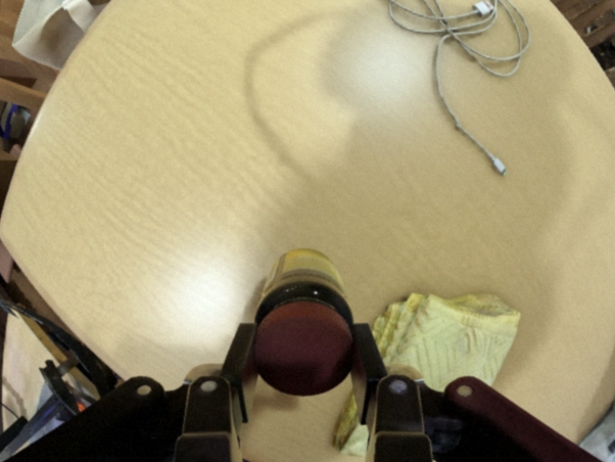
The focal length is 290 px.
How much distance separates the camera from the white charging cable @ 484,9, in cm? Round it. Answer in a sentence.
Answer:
The photo places the white charging cable @ 484,9 at a depth of 21 cm.
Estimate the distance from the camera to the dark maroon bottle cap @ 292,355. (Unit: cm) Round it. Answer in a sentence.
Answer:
Measured from the camera, the dark maroon bottle cap @ 292,355 is 10 cm away.
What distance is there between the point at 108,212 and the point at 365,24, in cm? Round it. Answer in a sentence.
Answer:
The Euclidean distance from the point at 108,212 to the point at 365,24 measures 31 cm.
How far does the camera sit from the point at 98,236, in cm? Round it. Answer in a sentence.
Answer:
The depth at the point at 98,236 is 25 cm.
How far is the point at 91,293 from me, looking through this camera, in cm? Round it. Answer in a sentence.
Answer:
From the viewpoint of this photo, the point at 91,293 is 26 cm away.
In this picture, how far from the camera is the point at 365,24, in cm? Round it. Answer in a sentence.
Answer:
The point at 365,24 has a depth from the camera of 22 cm.
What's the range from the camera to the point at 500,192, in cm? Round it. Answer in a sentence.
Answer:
From the look of it, the point at 500,192 is 24 cm from the camera.
